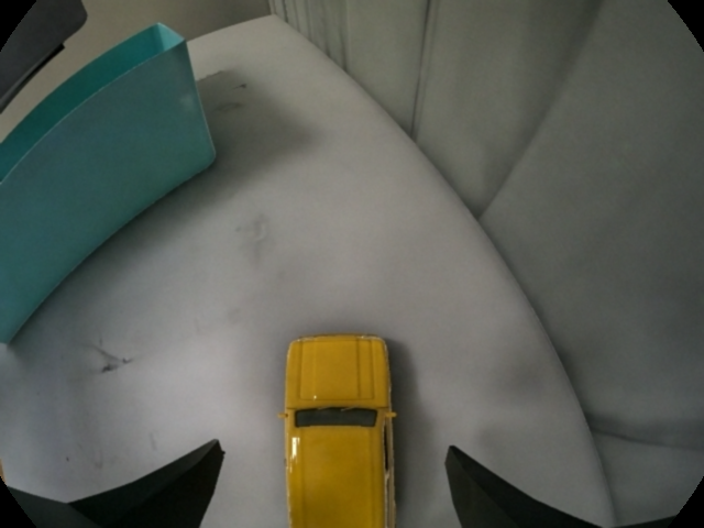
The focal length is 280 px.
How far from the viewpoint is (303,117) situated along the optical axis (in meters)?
0.22

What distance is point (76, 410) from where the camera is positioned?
10.8 cm

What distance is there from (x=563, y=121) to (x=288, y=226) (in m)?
0.15

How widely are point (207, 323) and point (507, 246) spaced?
175 millimetres

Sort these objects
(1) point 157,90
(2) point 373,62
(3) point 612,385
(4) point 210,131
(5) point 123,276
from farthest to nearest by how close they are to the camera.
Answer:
(4) point 210,131 > (2) point 373,62 > (5) point 123,276 > (1) point 157,90 > (3) point 612,385

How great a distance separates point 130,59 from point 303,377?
414 mm

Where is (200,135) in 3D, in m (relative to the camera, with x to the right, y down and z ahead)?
(-0.109, -0.092, 0.170)

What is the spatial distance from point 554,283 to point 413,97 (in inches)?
6.32

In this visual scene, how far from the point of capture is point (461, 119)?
5.49 inches

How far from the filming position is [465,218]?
16.8 centimetres

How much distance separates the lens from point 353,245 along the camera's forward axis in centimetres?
16.0

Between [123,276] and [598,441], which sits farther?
[123,276]

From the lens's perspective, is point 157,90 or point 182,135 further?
point 182,135

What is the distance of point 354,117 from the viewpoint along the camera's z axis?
0.22 metres

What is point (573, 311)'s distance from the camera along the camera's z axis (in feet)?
0.35

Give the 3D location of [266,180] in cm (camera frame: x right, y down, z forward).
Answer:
(-6.0, -5.8, 18.7)

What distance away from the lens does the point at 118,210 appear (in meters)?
0.16

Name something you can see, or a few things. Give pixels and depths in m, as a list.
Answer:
- yellow toy car [327, 448]: 0.079 m
- turquoise storage box [91, 166]: 0.120 m
